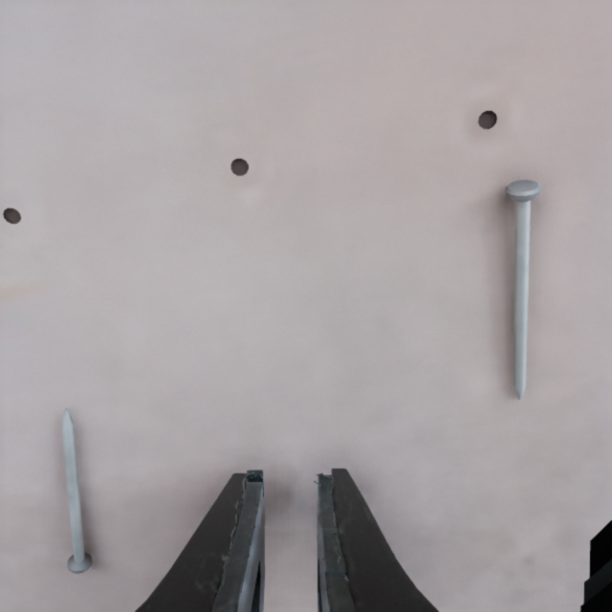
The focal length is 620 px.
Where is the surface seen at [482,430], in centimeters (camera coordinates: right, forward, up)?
(3.1, 10.9, -2.2)

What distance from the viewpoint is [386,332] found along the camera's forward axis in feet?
0.322

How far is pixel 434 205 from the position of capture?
0.087 meters

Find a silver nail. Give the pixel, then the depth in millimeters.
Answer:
[521, 257], 89 millimeters

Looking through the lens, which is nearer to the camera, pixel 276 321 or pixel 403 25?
pixel 403 25

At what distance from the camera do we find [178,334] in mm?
98

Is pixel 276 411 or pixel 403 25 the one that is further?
pixel 276 411

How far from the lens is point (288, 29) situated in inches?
2.99

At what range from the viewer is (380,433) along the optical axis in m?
0.109

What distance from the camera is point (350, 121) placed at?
82 millimetres

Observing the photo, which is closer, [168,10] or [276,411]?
[168,10]

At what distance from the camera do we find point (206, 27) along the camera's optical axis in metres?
0.076

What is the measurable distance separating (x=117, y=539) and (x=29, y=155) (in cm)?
7.7

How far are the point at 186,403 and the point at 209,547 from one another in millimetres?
31

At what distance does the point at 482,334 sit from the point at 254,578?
1.97 inches

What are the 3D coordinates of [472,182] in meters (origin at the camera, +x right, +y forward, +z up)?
(0.023, 0.086, 0.017)

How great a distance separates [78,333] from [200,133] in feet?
0.126

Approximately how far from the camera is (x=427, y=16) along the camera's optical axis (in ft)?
0.247
